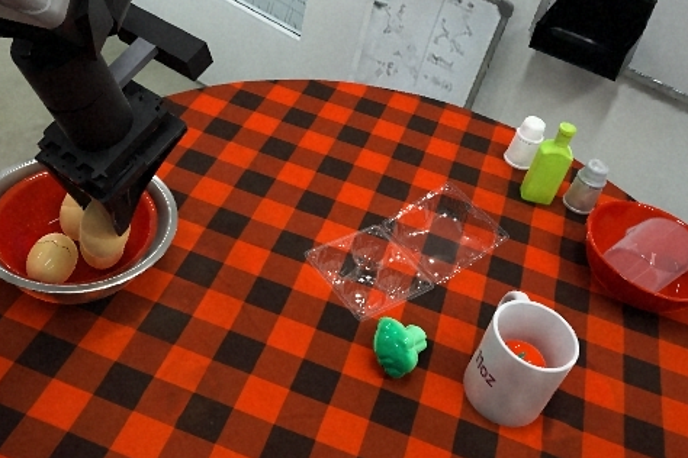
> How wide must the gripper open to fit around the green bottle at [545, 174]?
46 millimeters
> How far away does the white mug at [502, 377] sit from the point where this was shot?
699 millimeters
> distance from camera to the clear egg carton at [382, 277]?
843 millimeters
